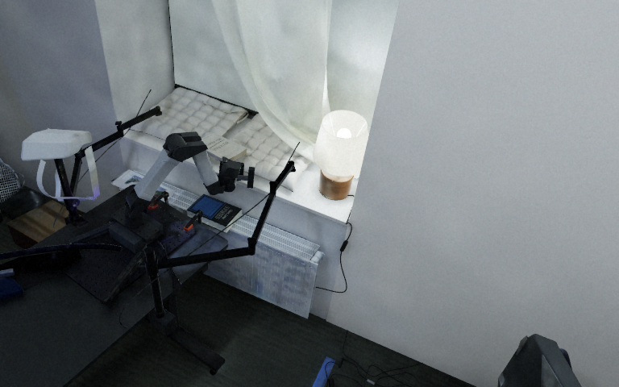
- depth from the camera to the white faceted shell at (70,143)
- 5.7 feet
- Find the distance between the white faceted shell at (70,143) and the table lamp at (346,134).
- 3.4 feet
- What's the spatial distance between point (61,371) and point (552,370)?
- 5.1 feet
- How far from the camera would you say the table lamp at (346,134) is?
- 6.8 feet
